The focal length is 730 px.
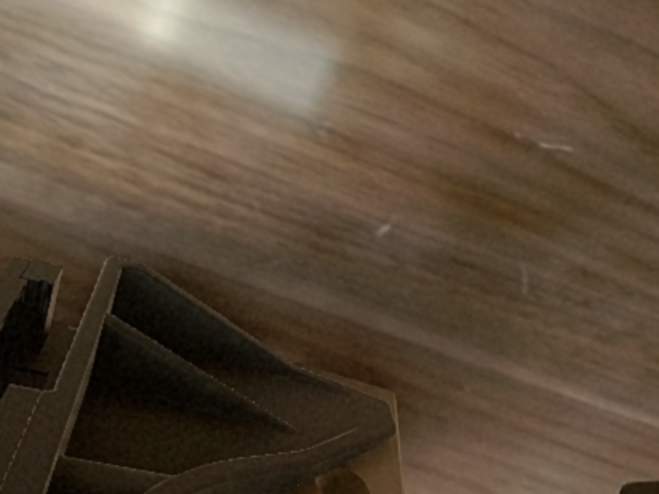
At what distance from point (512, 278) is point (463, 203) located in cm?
2.6

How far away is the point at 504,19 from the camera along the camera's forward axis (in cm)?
16.5

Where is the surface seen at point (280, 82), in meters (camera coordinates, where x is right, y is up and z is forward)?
(-0.011, 0.039, 0.169)

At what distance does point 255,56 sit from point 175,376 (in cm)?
7.4

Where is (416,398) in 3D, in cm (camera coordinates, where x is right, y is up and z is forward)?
(2.5, -4.3, 20.7)

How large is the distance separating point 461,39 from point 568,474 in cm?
13.4

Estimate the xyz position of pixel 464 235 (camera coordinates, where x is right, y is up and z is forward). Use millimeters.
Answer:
(35, 3, 187)

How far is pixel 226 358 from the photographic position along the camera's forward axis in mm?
176

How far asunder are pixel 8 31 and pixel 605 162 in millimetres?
145

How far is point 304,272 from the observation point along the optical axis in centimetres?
18.9

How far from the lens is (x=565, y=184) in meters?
0.182

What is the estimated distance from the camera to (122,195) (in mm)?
179

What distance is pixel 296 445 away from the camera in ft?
0.517

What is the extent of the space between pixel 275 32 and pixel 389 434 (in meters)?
0.099

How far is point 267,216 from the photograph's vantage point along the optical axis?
183 mm

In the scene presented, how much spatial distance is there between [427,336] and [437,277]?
0.059 feet

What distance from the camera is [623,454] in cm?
21.7

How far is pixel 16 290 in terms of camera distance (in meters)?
0.144
